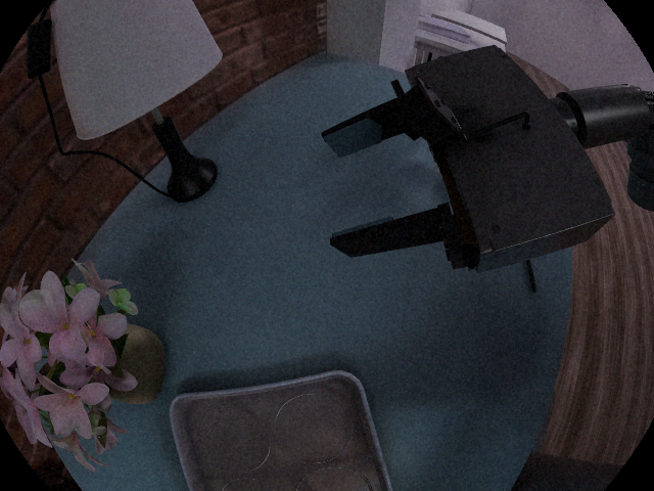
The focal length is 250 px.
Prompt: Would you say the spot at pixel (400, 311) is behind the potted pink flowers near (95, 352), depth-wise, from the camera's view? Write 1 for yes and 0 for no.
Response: 1

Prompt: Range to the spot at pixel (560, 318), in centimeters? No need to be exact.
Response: 27 cm.

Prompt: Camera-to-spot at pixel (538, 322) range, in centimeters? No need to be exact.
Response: 27 cm.

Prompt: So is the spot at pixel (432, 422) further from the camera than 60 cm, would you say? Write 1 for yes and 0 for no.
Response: 0

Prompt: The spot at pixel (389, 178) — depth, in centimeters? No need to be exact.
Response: 39 cm.

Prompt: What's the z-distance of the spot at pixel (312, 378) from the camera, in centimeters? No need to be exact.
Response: 23 cm.

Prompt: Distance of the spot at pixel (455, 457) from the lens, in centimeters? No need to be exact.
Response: 20 cm.

